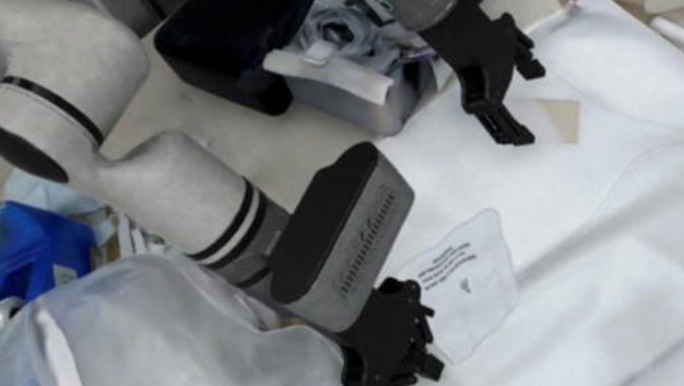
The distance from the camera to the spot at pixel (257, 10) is 23 in.
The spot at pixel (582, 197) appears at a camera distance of 21 in.
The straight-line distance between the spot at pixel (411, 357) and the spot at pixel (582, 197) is 8 in.
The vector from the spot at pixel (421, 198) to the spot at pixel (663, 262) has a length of 8 in.
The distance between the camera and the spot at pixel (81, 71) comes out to 12 in.
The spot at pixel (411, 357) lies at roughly 19 in from the camera.
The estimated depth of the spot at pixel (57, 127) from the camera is 12 in.
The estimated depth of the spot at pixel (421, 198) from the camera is 22 in.
